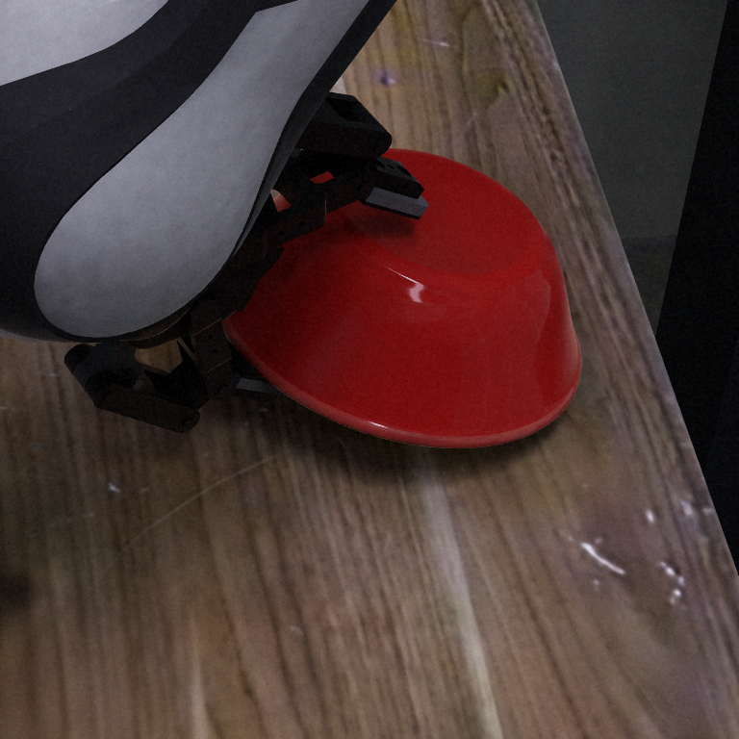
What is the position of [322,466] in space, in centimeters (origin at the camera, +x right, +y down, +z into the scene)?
(-1.9, 3.9, 91.0)

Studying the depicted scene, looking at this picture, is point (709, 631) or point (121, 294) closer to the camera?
point (121, 294)

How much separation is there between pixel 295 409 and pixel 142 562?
102 millimetres

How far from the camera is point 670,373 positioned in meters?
1.747

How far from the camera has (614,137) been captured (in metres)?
2.186

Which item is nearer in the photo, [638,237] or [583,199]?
[583,199]

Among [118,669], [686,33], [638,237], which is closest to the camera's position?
[118,669]

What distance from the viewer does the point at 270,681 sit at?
0.836 meters

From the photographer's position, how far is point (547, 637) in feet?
2.813

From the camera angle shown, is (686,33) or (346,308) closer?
(346,308)

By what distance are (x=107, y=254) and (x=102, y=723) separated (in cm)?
28.4

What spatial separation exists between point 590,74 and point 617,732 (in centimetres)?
136.3

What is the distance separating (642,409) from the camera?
0.942 metres

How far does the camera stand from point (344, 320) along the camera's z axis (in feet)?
2.858

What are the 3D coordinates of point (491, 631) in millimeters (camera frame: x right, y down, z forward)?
(47, 101, 858)

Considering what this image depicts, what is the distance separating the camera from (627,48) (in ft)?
6.912

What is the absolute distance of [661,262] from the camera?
2270 millimetres

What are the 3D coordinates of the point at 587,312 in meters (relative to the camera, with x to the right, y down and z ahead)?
(0.096, -0.025, 0.980)

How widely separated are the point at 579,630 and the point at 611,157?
138.9 cm

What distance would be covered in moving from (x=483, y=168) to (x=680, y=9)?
3.596ft

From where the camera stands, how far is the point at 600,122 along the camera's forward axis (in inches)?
85.40

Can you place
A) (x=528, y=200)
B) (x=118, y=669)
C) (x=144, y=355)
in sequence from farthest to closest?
(x=528, y=200)
(x=144, y=355)
(x=118, y=669)

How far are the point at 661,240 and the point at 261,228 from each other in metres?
1.515
